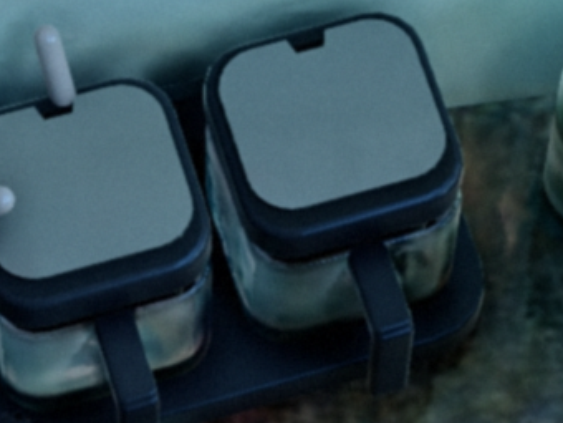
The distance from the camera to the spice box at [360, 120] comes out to 1.27 m.
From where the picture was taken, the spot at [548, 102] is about 1.39 m away.
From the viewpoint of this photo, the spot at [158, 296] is 1.26 m away.
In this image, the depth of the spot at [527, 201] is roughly 1.37 m.
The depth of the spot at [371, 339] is 1.27 m.
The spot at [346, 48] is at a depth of 1.28 m.
